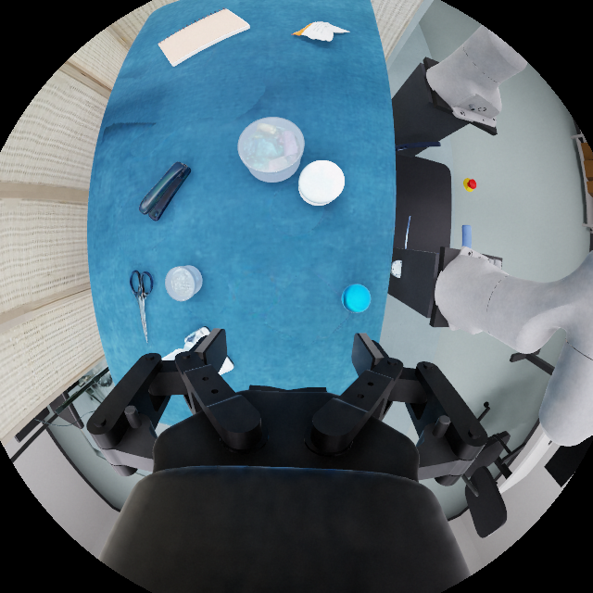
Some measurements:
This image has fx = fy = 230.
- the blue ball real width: 49 mm
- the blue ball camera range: 368 mm
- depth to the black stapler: 328 mm
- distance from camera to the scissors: 421 mm
